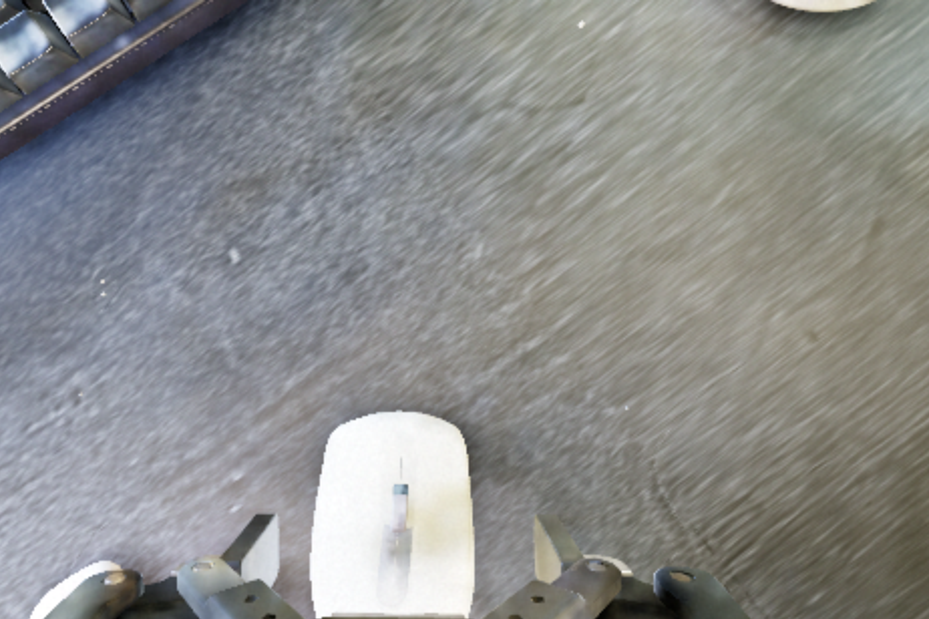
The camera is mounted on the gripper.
Input: Before grasping, in my camera's picture, do I need to go up or down to point straight at the surface at (463, 167)? Answer in a sentence.
Output: Go up to aim at the surface at (463, 167).
Input: The surface at (771, 501), relative to the gripper: left side or right side? Tell me briefly.
Output: Right.
Input: how much further does the gripper need to advance to be level with the surface at (771, 501)
I need it in millimetres. Tell me briefly.
Output: 29 mm more.
Input: The gripper tips — how far from the surface at (588, 435) in millimetres? Tell me briefly.
Output: Something like 83 mm.
Input: What's the lateral misalignment of the surface at (463, 167) relative to the jaws in millimetres? Answer in a sentence.
Output: I'd say 22 mm to the right.
